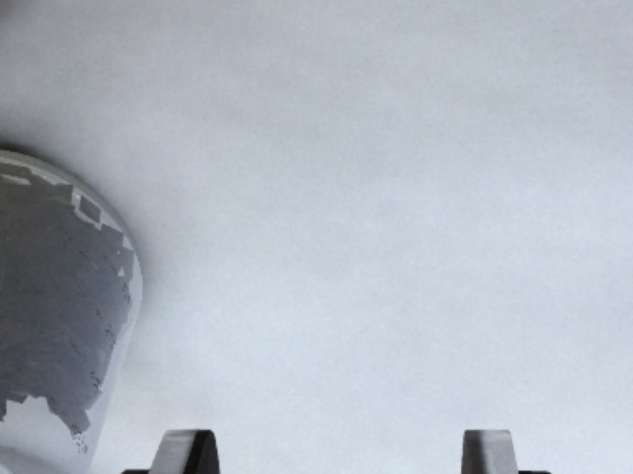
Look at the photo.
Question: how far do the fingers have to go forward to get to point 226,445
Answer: 11.1 cm

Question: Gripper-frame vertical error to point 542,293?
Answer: Down by 3.3 cm

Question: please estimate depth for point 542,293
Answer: 22.6 cm

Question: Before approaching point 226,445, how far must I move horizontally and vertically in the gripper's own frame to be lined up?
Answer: Left by 4.9 cm / down by 10.1 cm

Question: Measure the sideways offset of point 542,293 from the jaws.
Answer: Right by 5.0 cm

